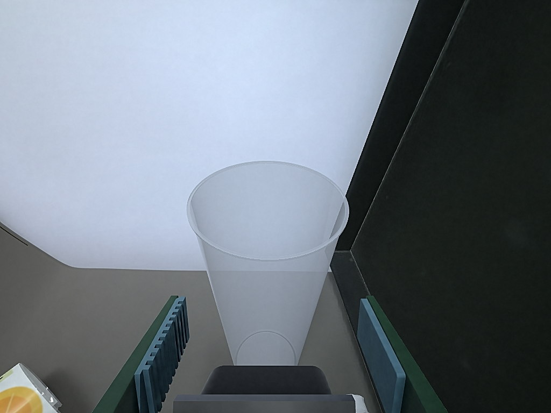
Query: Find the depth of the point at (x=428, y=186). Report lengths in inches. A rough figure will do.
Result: 9
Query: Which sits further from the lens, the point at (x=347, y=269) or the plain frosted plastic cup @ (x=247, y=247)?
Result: point at (x=347, y=269)
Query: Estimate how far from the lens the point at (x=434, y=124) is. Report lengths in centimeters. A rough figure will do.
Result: 21
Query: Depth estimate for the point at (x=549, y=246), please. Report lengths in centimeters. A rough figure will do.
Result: 14
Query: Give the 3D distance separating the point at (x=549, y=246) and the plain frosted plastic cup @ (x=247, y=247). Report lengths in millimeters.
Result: 168
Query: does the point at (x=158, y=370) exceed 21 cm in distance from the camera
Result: no
